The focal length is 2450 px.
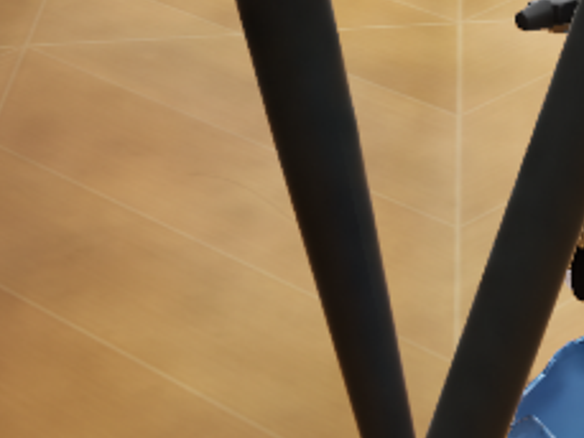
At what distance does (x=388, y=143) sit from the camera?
1957mm

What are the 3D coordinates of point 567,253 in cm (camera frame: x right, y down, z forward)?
(6.9, 0.9, 61.3)

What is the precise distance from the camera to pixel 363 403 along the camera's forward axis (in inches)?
50.82

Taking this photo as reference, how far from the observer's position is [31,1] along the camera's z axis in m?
2.301

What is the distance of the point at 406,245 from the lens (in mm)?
1800

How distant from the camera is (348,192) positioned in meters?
1.246

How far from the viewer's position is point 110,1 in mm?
2284

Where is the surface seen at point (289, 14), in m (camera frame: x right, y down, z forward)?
(-0.001, -0.102, 1.209)

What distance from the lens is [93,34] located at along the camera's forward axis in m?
2.216

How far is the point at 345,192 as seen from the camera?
4.087 ft

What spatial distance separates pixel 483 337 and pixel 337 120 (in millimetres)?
622

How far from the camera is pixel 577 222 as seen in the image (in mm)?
610

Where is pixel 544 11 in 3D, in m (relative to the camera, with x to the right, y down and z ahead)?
(0.109, -0.090, 1.053)
